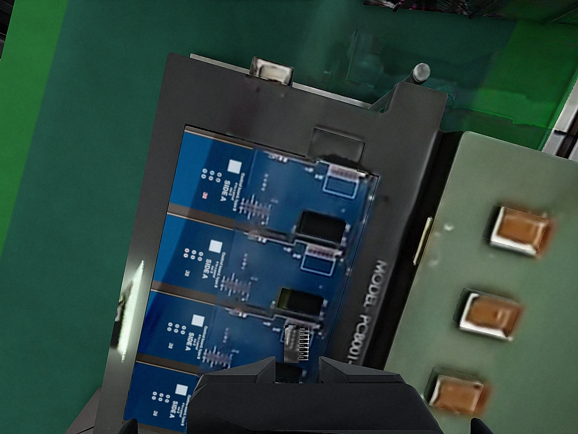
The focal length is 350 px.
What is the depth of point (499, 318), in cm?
17.7
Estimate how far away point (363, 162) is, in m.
0.193
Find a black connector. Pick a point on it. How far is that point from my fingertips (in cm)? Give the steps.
Where the fingertips would meet: pixel (297, 368), depth ~ 18.7 cm
Black connector: pixel (292, 345), depth ~ 20.2 cm
Forward = object depth - fingertip depth = 20.2 - 18.7 = 1.5 cm
Right of the fingertips ~ -0.2 cm
Down from the fingertips ~ -0.7 cm
Total distance = sqrt(forward**2 + right**2 + down**2) = sqrt(1.5**2 + (-0.2)**2 + (-0.7)**2) = 1.7 cm
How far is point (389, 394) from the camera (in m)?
0.105
